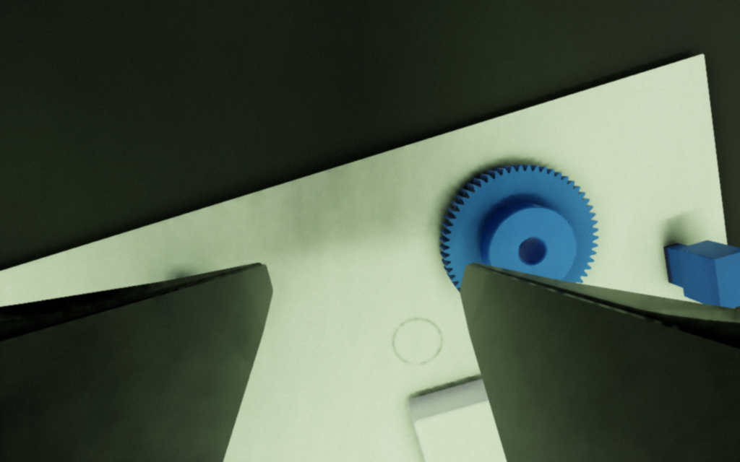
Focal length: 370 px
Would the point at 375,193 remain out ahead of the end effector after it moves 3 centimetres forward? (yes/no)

yes

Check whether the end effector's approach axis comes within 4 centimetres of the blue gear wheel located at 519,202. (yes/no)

no

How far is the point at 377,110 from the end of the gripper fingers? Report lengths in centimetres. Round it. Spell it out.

eight centimetres

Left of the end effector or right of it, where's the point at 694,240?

right

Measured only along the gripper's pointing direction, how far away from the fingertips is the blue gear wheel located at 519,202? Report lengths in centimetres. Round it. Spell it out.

five centimetres

